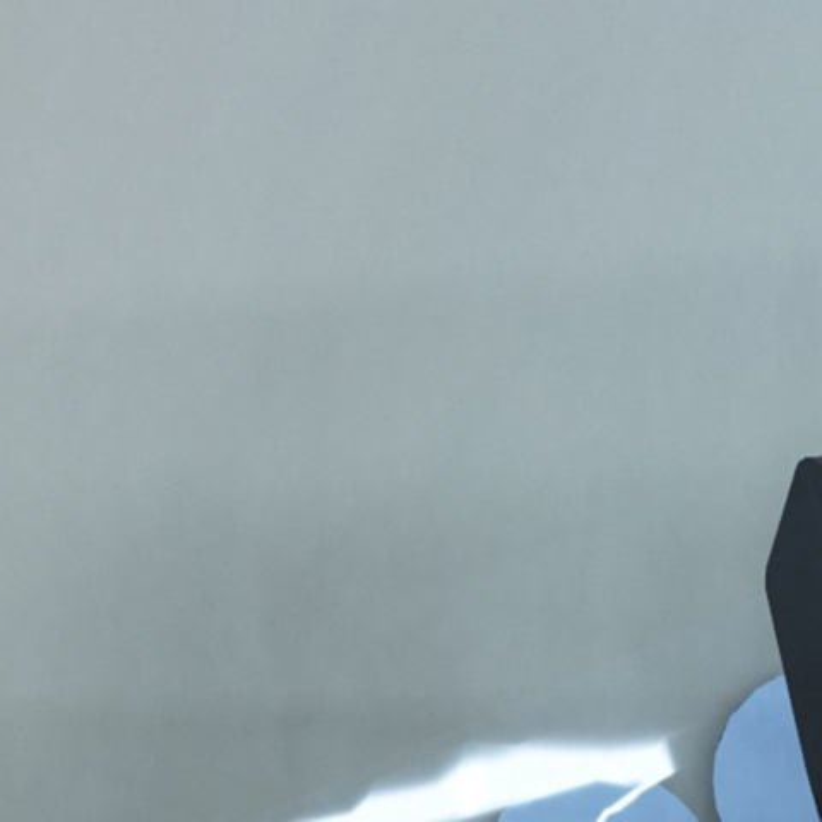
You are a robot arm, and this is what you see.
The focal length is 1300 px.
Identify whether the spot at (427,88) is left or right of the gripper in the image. right
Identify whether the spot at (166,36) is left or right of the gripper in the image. left
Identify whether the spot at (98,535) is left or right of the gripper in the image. left
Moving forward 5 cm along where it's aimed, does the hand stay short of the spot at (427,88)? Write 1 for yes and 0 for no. 1
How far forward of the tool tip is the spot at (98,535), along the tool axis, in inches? 2.0 in
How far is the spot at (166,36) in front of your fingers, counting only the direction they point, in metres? 0.103 m
